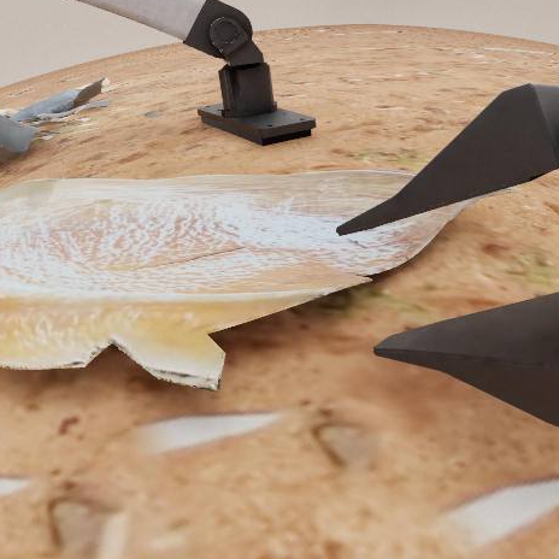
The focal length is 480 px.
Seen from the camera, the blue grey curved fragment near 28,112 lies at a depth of 36.3 in.
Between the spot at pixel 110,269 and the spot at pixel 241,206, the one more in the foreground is the spot at pixel 110,269.
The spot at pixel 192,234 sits 12.1 in from the camera.
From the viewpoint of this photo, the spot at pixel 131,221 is 12.5 in away.
